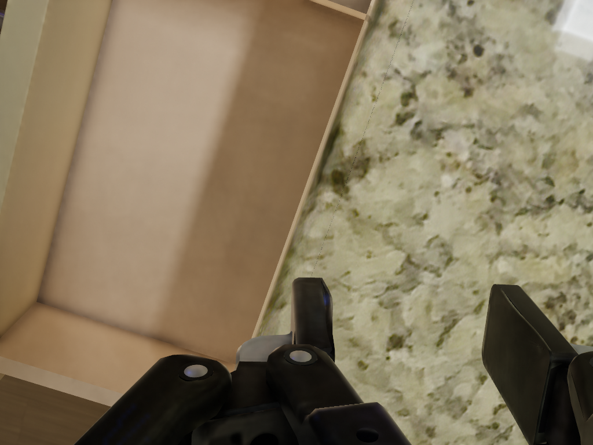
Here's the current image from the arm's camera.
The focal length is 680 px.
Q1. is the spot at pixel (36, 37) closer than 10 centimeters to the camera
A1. no

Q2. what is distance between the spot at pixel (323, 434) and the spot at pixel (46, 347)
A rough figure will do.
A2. 34 centimeters

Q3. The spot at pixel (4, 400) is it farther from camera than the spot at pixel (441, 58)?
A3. yes

